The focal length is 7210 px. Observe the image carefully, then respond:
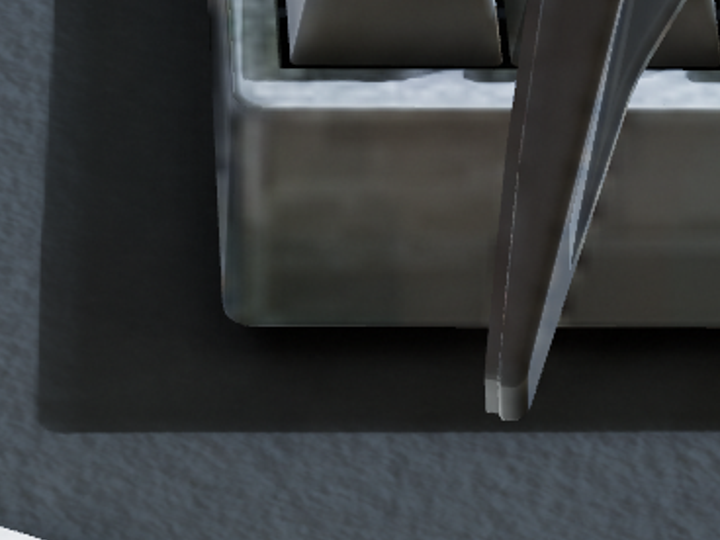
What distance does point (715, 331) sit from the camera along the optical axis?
63.8 centimetres

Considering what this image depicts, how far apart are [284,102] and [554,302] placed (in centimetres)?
8.4

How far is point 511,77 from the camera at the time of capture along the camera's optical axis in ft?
2.04

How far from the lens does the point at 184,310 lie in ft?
2.09

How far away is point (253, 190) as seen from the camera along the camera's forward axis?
2.039 ft

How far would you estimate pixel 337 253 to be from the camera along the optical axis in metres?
0.63

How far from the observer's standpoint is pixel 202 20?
666mm

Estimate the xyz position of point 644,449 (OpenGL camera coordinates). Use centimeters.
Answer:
(2.5, -1.6, -62.7)

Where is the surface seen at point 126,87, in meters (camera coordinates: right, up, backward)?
(-0.021, 0.017, -0.659)

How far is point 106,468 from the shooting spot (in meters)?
0.62

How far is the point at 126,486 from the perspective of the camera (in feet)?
2.04

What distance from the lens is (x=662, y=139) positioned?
620 mm

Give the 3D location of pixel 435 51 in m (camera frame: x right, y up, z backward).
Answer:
(0.006, 0.019, -0.622)

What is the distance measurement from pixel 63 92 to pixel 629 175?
62 mm
